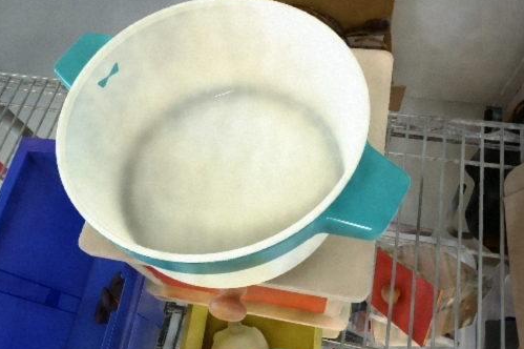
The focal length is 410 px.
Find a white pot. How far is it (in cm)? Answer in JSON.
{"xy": [226, 83], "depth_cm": 23.2}
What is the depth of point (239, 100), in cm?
23.4
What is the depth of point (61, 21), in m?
1.68
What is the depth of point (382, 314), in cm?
63.7
